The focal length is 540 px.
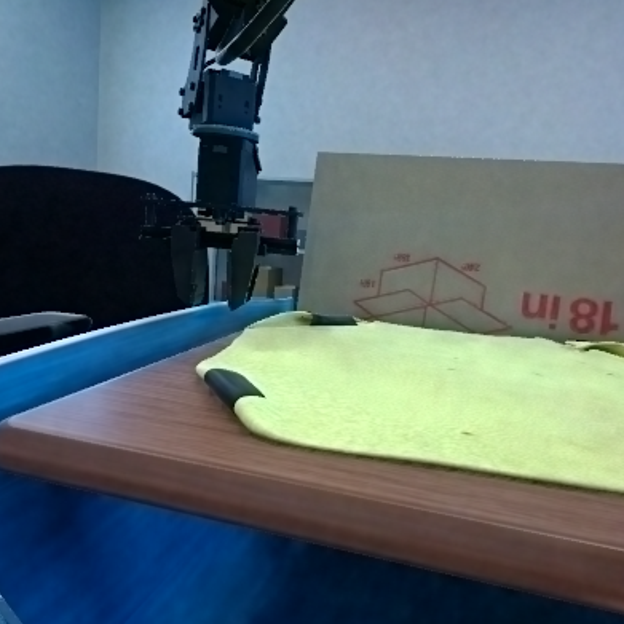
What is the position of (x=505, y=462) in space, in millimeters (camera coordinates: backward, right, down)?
(-196, 71, 55)

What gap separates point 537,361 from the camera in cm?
37.1

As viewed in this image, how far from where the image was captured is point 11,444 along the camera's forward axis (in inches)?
8.00

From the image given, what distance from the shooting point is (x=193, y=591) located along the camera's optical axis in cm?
39.0

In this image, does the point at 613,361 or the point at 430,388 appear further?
the point at 613,361

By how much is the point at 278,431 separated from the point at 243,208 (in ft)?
0.54

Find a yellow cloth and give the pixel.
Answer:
[334,393]

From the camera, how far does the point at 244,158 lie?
32.7 cm

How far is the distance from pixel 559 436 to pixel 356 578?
296 mm

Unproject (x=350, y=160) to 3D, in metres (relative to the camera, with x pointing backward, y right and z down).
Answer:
(-0.535, 0.039, -0.153)

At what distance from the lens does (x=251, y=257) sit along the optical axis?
1.088 ft

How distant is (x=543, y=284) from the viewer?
47.3 cm

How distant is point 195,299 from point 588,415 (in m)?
0.23

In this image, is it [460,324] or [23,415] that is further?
[460,324]

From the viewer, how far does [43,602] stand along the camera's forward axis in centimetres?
26.3

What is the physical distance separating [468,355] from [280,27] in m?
0.24

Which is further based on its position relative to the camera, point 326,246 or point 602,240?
point 326,246

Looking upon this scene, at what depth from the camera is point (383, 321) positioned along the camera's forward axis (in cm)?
51.6
